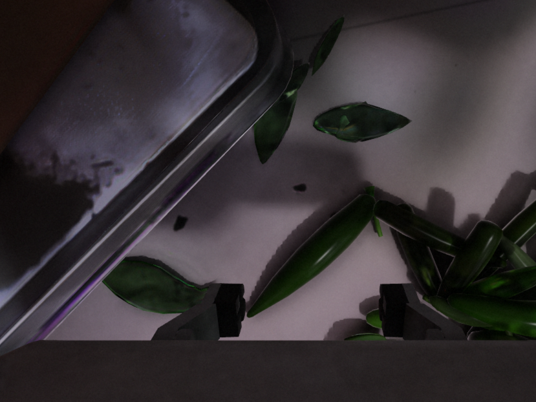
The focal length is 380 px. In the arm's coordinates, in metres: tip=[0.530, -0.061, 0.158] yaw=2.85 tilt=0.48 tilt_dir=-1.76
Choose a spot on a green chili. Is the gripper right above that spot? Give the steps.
Green chili: at (335, 241)
Spot straight below the gripper: (321, 274)
Gap right in the image ≈ 0.011 m
Gap up in the image ≈ 0.024 m
Image right, in the arm's axes = (cos(yaw), sin(yaw)) = (cos(2.85), sin(2.85)) = (-0.958, 0.287)
Image up, in the arm's axes = (-sin(yaw), cos(yaw)) = (-0.287, -0.958)
Move = gap right · image right + gap up · image up = 0.011 · (-0.958, 0.287) + 0.024 · (-0.287, -0.958) = (-0.017, -0.020) m
Target = tip + move = (0.530, -0.061) + (-0.017, -0.020) = (0.513, -0.081) m
Length of the move = √((-0.017)² + (-0.020)²) = 0.026 m
Lined up (within 0.02 m)? 0.026 ≥ 0.02, so no
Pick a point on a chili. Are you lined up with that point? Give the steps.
Chili: at (525, 311)
Spot straight below the gripper: (321, 274)
Gap right in the image ≈ 0.123 m
Gap up in the image ≈ -0.017 m
Image right, in the arm's axes = (cos(yaw), sin(yaw)) = (cos(2.85), sin(2.85)) = (-0.958, 0.287)
Image up, in the arm's axes = (-sin(yaw), cos(yaw)) = (-0.287, -0.958)
Move = gap right · image right + gap up · image up = 0.123 · (-0.958, 0.287) + (-0.017) · (-0.287, -0.958) = (-0.113, 0.052) m
Target = tip + move = (0.530, -0.061) + (-0.113, 0.052) = (0.417, -0.009) m
Length of the move = √((-0.113)² + 0.052²) = 0.124 m
Lined up (within 0.02 m)? 0.124 ≥ 0.02, so no
